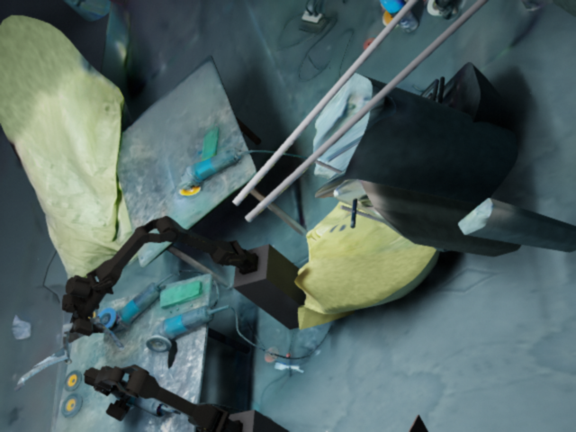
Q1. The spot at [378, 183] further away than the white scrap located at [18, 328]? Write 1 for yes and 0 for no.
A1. 0

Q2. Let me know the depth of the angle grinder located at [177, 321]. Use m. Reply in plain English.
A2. The z-distance from the camera to the angle grinder located at [177, 321] is 3.67 m.

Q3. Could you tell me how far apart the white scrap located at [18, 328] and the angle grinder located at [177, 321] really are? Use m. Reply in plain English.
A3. The angle grinder located at [177, 321] lies at a distance from the white scrap located at [18, 328] of about 1.71 m.

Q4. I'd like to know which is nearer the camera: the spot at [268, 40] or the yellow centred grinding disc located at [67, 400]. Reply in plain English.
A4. When the spot at [268, 40] and the yellow centred grinding disc located at [67, 400] are compared by distance to the camera, the closer is the yellow centred grinding disc located at [67, 400].

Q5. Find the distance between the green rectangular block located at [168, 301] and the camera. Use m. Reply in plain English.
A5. Judging by eye, the green rectangular block located at [168, 301] is 3.80 m from the camera.

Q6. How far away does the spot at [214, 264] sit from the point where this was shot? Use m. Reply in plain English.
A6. In this image, the depth of the spot at [214, 264] is roughly 4.33 m.

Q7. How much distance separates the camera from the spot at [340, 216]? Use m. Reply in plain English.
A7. From the lens, the spot at [340, 216] is about 3.70 m away.

